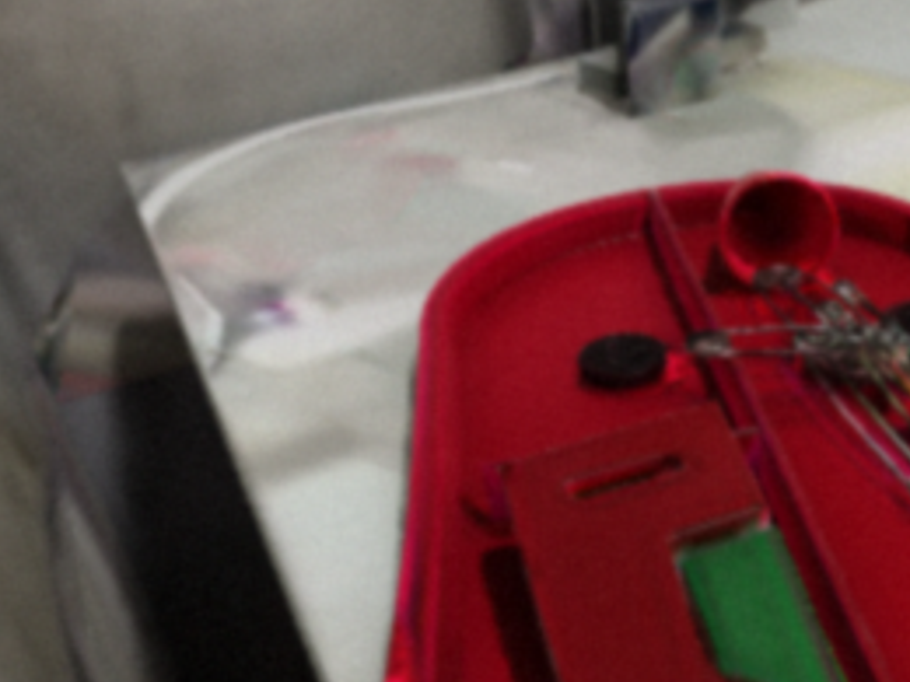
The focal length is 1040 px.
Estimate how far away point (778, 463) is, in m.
0.096
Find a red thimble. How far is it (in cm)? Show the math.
Position in the image: (806, 222)
Edge pixels: (717, 227), (840, 227)
Apparent span = 840 - 717 = 123 px
Real span ≈ 1.7 cm
Depth = focal length · real span / apparent span = 1040 · 1.7 / 123 = 14.4 cm
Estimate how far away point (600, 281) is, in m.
0.150
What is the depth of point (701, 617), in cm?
7.9
